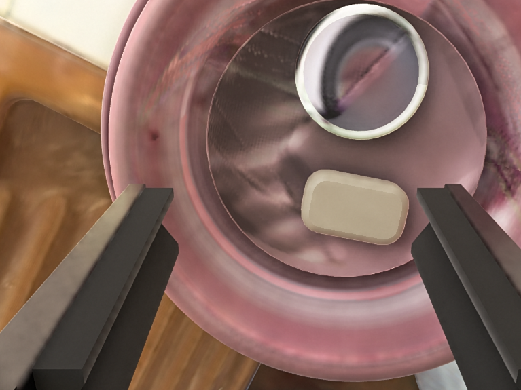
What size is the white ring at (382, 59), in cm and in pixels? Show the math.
Real size ≈ 4.8 cm
Edges: (331, 132), (392, 10)
Size in the image = √((392 − 331)² + (132 − 10)²) = 136 px
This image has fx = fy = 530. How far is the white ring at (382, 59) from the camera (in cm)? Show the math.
Depth = focal length × real size / size in the image = 530 × 4.8 / 136 = 18.7 cm
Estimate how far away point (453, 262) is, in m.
0.11
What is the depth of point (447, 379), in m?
0.53
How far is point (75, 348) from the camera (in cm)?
8.3
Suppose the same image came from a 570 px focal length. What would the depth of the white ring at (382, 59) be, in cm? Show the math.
Depth = focal length × real size / size in the image = 570 × 4.8 / 136 = 20.1 cm
